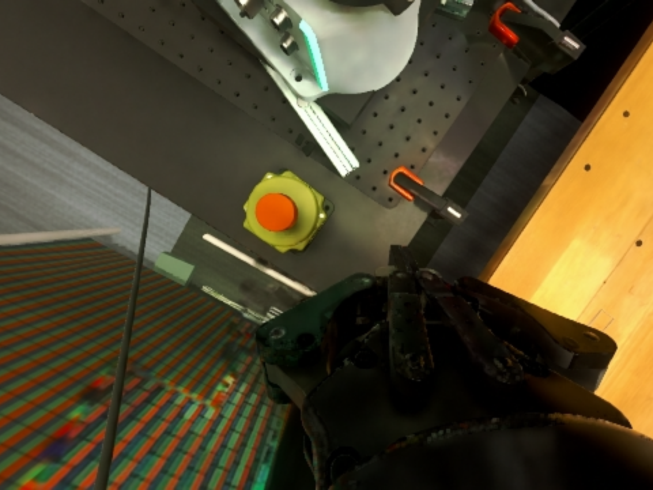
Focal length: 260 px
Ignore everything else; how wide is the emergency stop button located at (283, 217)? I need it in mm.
84 mm
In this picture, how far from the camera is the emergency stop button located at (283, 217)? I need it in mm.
258 mm
